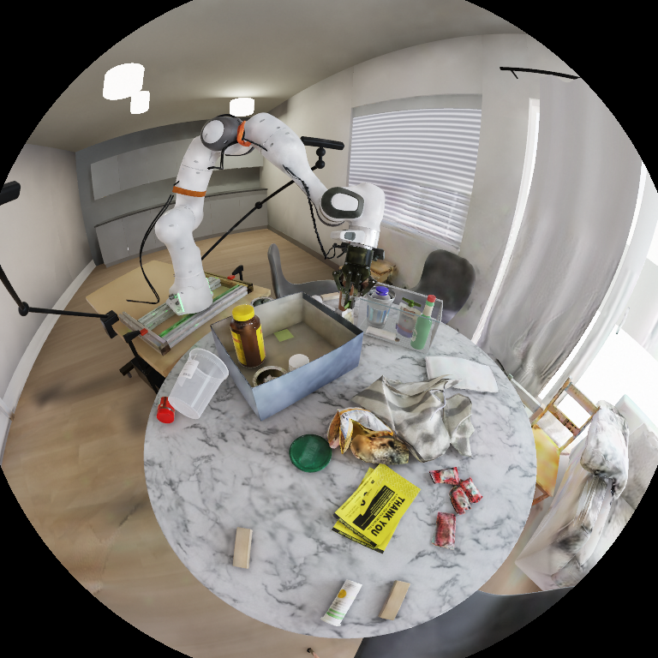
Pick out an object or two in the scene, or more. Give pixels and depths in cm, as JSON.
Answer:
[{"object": "yellow cards", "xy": [391, 511], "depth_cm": 35.3}, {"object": "brown jar", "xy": [245, 340], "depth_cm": 57.9}, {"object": "snack bag", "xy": [363, 419], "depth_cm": 45.2}, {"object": "clear plastic container", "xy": [185, 391], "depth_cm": 45.1}, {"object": "striped cloth", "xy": [434, 433], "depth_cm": 44.1}]

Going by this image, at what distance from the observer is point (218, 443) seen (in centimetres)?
45.2

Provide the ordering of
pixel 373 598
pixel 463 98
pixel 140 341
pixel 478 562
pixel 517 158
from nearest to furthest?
pixel 373 598 < pixel 478 562 < pixel 140 341 < pixel 517 158 < pixel 463 98

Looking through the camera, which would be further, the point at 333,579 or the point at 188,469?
the point at 188,469

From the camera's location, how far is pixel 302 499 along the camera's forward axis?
14.80 inches

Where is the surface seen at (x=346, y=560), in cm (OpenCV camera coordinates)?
(2.9, 38.9, 28.1)

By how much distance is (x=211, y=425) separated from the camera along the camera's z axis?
0.485 m

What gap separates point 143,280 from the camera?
1156 mm

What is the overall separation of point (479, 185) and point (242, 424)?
1.840 m

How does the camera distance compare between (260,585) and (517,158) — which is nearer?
(260,585)

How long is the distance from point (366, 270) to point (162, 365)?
0.691 metres

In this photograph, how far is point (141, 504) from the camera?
2.502 feet

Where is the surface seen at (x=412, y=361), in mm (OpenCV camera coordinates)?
(248, 98, 696)

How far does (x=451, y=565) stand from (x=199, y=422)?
0.607 m

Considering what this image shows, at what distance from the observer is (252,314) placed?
0.571 meters

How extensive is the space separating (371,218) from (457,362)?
49.0 centimetres

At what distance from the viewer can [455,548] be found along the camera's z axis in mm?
278

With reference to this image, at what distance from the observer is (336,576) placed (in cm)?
25.6
